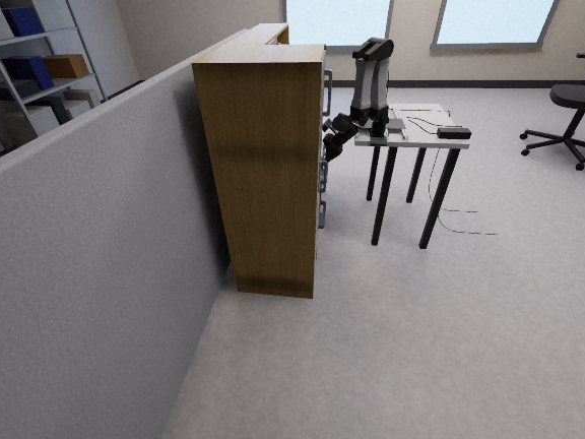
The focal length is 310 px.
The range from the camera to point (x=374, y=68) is 4.0 ft.
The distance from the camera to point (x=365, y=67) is 3.8 ft.
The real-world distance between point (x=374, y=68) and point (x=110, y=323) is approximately 4.1 ft.
